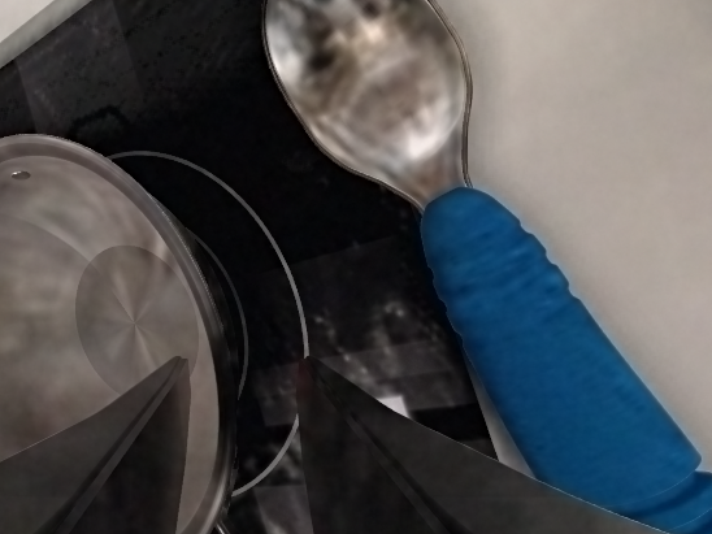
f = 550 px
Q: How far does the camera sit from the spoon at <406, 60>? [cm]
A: Estimated at 9.8cm.
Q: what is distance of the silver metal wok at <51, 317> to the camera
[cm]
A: It's roughly 13.7cm from the lens.
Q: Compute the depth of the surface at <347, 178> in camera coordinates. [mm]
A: Close to 109mm.
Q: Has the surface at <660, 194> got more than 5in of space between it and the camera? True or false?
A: false
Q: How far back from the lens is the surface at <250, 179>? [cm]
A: Approximately 11.5cm.
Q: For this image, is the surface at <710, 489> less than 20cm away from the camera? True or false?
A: true
